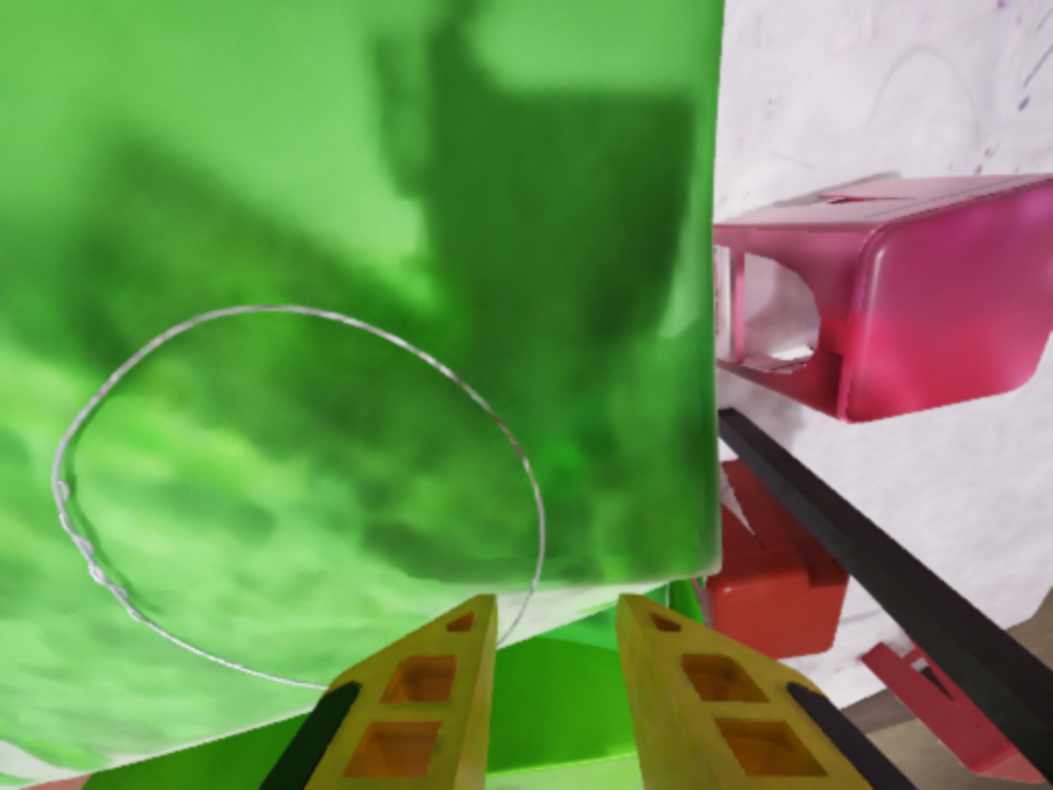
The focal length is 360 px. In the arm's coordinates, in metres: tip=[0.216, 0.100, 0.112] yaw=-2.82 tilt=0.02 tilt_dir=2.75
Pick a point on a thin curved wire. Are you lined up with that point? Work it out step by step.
Thin curved wire: at (85, 546)
Spot straight below the gripper: (549, 528)
Error right in the picture ≈ -0.144 m
Error up in the picture ≈ -0.002 m
Picture right, in the arm's axes = (cos(yaw), sin(yaw)) = (cos(-2.82), sin(-2.82)) = (-0.949, -0.316)
Picture up, in the arm's axes = (-sin(yaw), cos(yaw)) = (0.316, -0.949)
Move = error right * picture right + error up * picture up = -0.144 * (-0.949, -0.316) + (-0.002) * (0.316, -0.949) = (0.136, 0.047) m
Goal = tip + move = (0.216, 0.100) + (0.136, 0.047) = (0.352, 0.147) m
Distance to move = sqrt(0.136^2 + 0.047^2) = 0.144 m
Lined up (within 0.02 m)? 0.144 >= 0.02, so no
